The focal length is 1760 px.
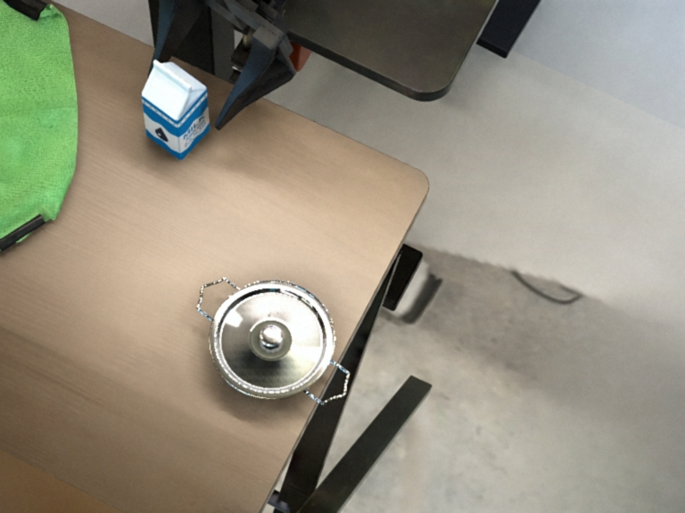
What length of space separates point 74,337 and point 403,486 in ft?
2.577

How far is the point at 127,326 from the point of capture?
143.1 centimetres

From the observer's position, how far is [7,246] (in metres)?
1.445

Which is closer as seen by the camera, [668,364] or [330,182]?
[330,182]

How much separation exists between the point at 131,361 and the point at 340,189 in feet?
0.754

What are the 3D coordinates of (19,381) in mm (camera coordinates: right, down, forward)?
(-259, 100, 1409)

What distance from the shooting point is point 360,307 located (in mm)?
1446

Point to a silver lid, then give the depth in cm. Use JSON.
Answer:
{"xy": [257, 359], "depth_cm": 139.0}

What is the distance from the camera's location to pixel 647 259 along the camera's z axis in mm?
2260

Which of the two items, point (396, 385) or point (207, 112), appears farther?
point (396, 385)

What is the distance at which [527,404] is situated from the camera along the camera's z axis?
2.173 metres

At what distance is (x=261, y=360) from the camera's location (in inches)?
54.73

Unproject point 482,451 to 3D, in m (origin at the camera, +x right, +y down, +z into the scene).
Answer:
(0.170, 0.239, 2.146)

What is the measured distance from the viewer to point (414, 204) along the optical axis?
4.869ft

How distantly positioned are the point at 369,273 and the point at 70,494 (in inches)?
13.37

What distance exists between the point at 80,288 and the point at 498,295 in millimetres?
889

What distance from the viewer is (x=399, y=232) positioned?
1.474 metres

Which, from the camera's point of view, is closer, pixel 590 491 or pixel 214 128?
pixel 214 128
